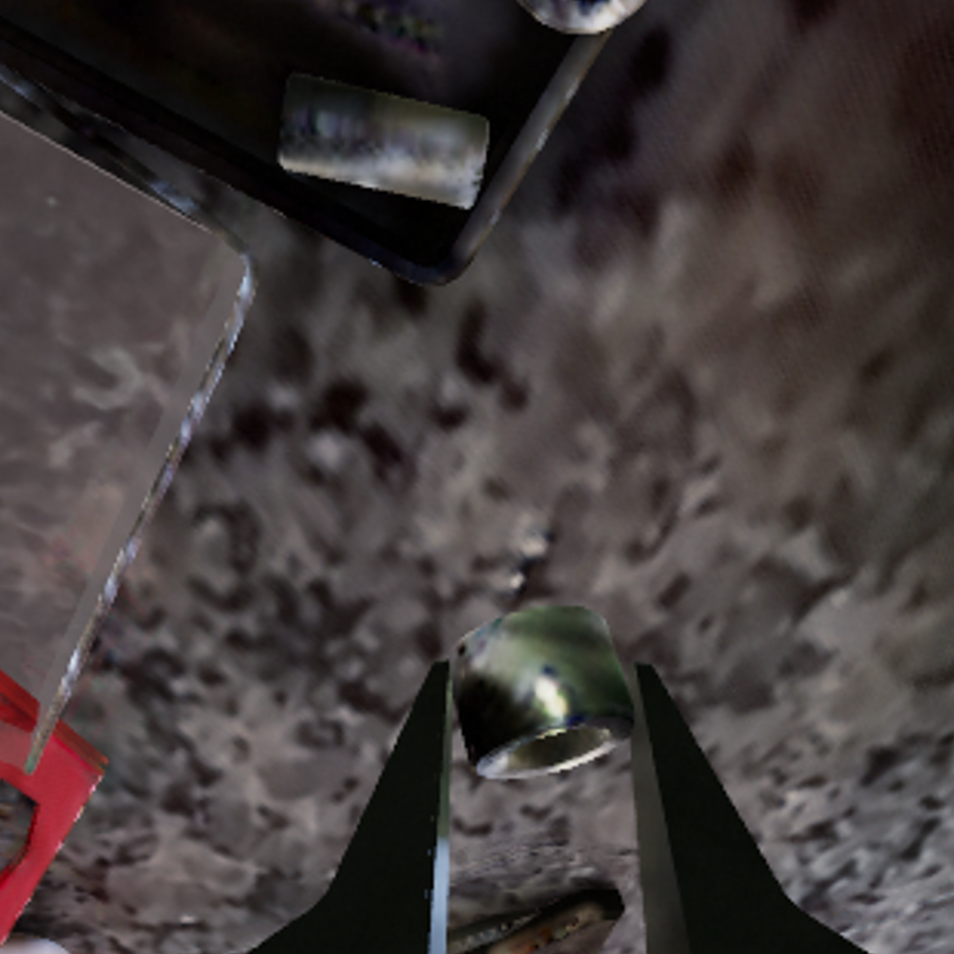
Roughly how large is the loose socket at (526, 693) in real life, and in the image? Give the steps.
Real span ≈ 1.5 cm
Edge pixels: (455, 711), (620, 670)
Span in the image = sqrt((620 - 455)^2 + (711 - 670)^2) = 170 px
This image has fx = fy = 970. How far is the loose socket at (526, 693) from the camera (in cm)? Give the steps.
Distance = focal length * real span / span in the image = 970 * 1.5 / 170 = 8.6 cm
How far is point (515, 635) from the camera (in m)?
0.085
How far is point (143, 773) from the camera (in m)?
0.181
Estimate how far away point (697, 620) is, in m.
0.169
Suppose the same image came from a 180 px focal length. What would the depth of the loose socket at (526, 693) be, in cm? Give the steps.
Distance = focal length * real span / span in the image = 180 * 1.5 / 170 = 1.6 cm
